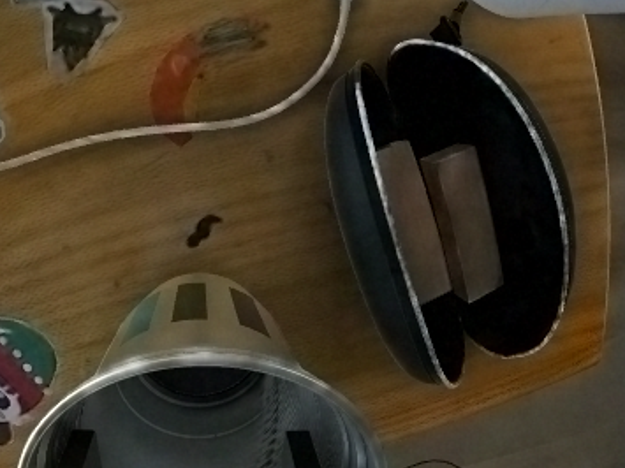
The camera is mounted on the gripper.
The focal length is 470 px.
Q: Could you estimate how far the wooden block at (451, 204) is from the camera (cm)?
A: 21.8 cm
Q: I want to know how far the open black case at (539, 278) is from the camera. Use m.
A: 0.232 m
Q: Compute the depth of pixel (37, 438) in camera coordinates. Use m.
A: 0.084 m
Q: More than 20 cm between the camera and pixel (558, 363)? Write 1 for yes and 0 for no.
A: 1
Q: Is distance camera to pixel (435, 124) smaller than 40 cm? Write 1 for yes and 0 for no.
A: 1
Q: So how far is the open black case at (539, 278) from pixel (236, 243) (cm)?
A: 15.9 cm
